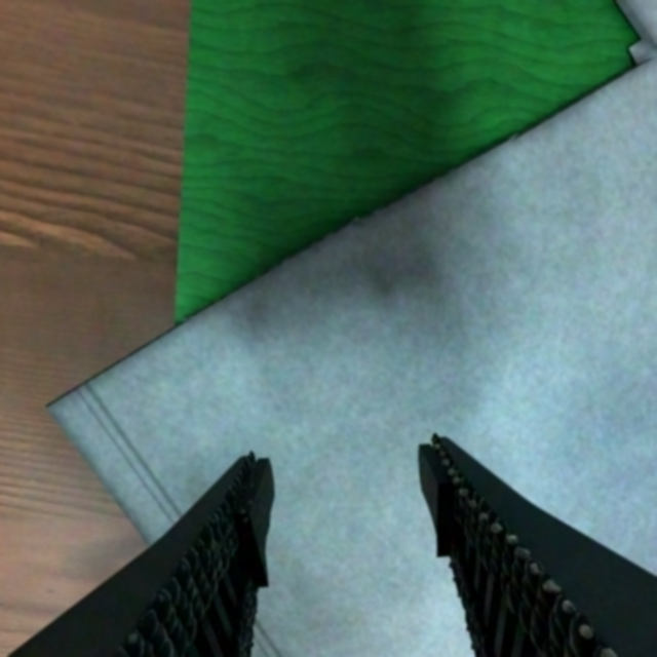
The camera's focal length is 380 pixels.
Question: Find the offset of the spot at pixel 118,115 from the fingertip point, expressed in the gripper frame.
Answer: Left by 0.136 m, up by 0.094 m, forward by 0.198 m.

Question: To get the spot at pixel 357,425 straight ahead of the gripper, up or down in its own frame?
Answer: Down.

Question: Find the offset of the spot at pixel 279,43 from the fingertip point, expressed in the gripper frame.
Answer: Left by 0.022 m, up by 0.110 m, forward by 0.097 m.

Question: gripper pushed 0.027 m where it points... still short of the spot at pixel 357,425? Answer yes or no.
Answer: Yes.

